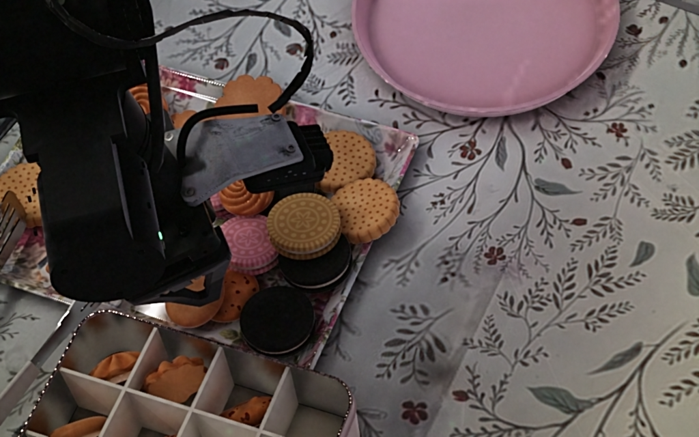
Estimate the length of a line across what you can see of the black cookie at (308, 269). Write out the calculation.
Actual size ≈ 4.8 cm
Endpoints: (283, 278), (352, 255)
Size in pixels = √((352 − 283)² + (278 − 255)²) = 73 px
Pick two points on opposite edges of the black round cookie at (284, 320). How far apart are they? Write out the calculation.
Actual size ≈ 4.9 cm
Endpoints: (241, 331), (314, 313)
Size in pixels = √((314 − 241)² + (331 − 313)²) = 75 px
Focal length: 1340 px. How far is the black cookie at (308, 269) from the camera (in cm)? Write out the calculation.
Depth = focal length × actual size / size in pixels = 1340 × 4.8 / 73 = 88.1 cm
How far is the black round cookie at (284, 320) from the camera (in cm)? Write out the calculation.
Depth = focal length × actual size / size in pixels = 1340 × 4.9 / 75 = 87.5 cm
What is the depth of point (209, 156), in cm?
77.6
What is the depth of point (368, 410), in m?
0.85
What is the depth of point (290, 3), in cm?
105.5
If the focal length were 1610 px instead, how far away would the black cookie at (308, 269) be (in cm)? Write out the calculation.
Depth = focal length × actual size / size in pixels = 1610 × 4.8 / 73 = 105.9 cm
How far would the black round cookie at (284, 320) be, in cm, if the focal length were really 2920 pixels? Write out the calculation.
Depth = focal length × actual size / size in pixels = 2920 × 4.9 / 75 = 190.8 cm
